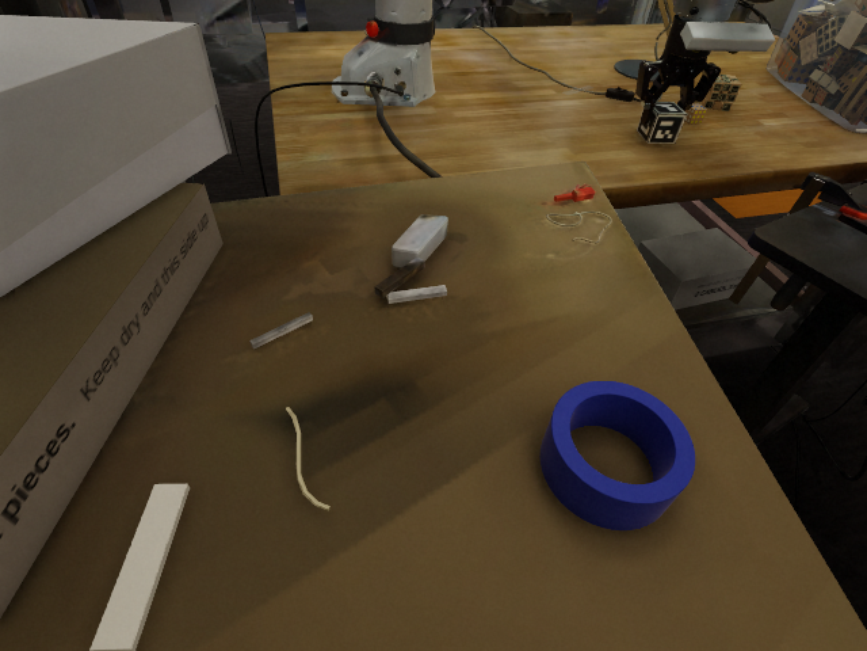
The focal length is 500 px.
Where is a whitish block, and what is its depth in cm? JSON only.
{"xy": [428, 232], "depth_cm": 56.7}
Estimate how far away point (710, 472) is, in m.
0.402
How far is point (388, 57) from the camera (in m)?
0.983
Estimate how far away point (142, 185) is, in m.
0.481
